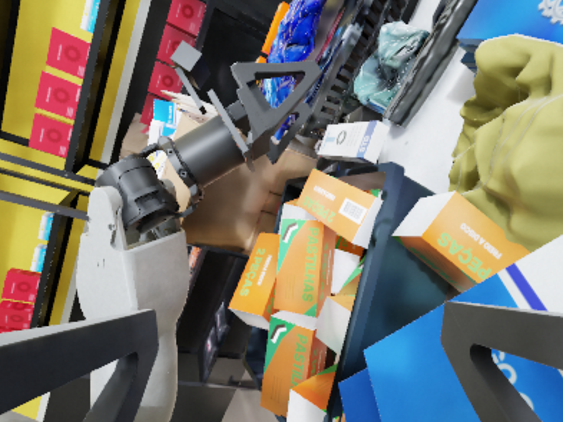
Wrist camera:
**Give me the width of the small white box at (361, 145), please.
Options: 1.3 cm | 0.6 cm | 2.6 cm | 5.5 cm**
5.5 cm

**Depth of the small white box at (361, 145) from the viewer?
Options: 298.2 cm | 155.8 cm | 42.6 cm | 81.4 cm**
42.6 cm

